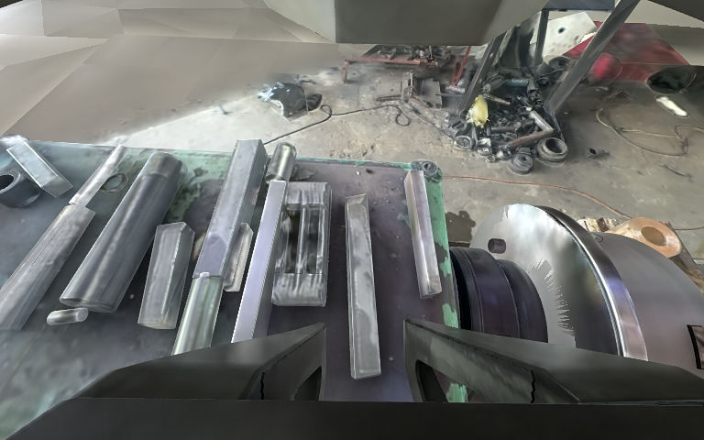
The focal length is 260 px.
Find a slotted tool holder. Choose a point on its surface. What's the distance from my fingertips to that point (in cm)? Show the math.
Where the fingertips would meet: at (364, 336), depth ≈ 10.0 cm
Slotted tool holder: at (306, 280), depth ≈ 12.3 cm
Ahead = object depth − fingertip depth = 12.3 − 10.0 = 2.3 cm
Right of the fingertips ≈ -2.6 cm
Down from the fingertips ≈ -1.6 cm
Distance = √(ahead² + right² + down²) = √(2.3² + (-2.6)² + (-1.6)²) = 3.8 cm
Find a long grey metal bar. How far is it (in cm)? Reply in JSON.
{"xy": [209, 260], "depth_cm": 12.6}
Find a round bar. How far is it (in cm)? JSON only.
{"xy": [92, 291], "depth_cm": 11.5}
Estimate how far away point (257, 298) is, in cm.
11.5
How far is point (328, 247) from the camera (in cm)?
14.6
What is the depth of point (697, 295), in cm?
16.1
